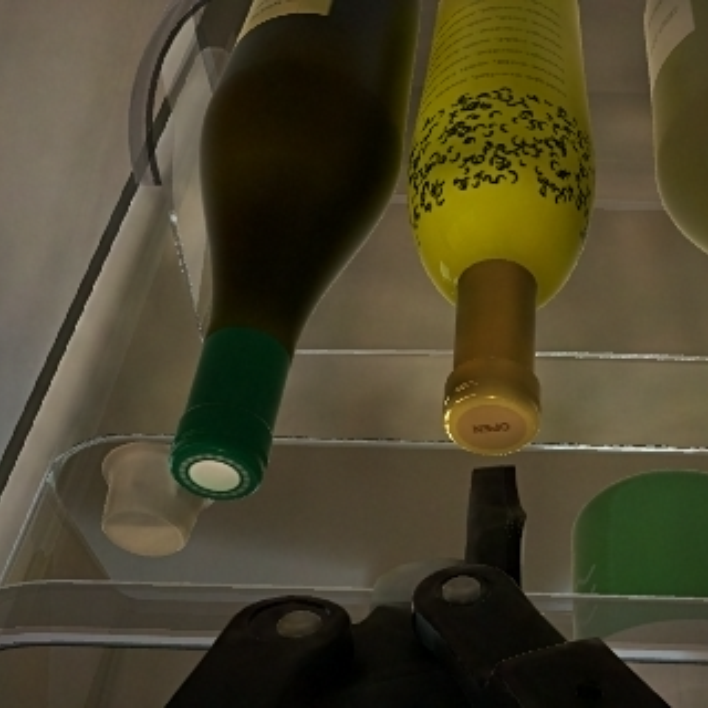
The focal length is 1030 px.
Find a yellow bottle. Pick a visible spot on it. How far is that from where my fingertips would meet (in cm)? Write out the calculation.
Where the fingertips would meet: pixel (690, 506), depth ≈ 17.1 cm
Yellow bottle: pixel (514, 235), depth ≈ 33.9 cm
Forward = object depth - fingertip depth = 33.9 - 17.1 = 16.8 cm
Right of the fingertips ≈ -2.6 cm
Down from the fingertips ≈ -6.4 cm
Total distance = sqrt(forward^2 + right^2 + down^2) = sqrt(16.8^2 + (-2.6)^2 + (-6.4)^2) = 18.2 cm
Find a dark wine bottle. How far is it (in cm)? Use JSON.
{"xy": [271, 226], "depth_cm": 34.2}
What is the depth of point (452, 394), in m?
0.306
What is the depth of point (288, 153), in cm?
35.6
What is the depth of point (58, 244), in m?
1.474
